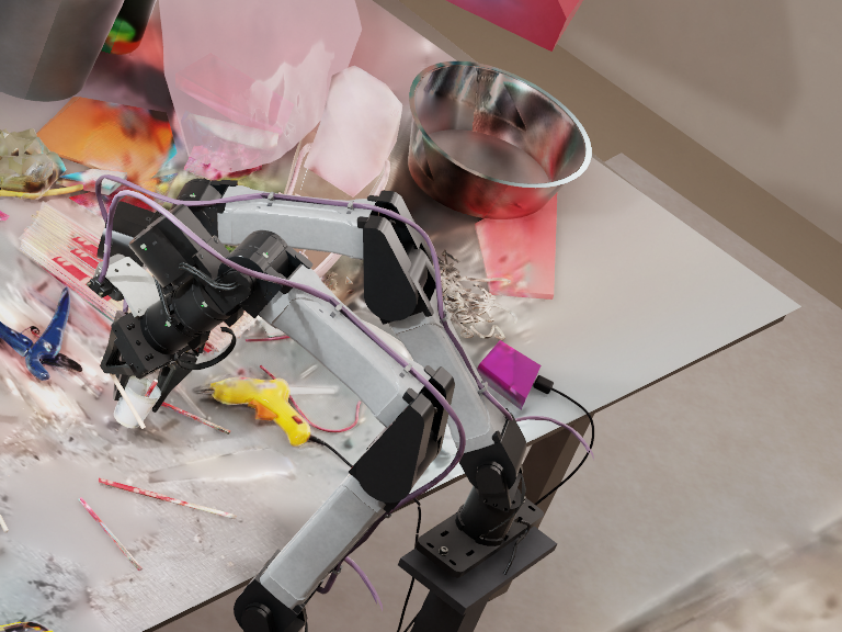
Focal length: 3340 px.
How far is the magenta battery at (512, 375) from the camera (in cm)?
441.4
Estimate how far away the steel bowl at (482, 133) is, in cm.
501.9
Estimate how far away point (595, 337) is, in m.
4.583
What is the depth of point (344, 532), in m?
3.568
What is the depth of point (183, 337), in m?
3.539
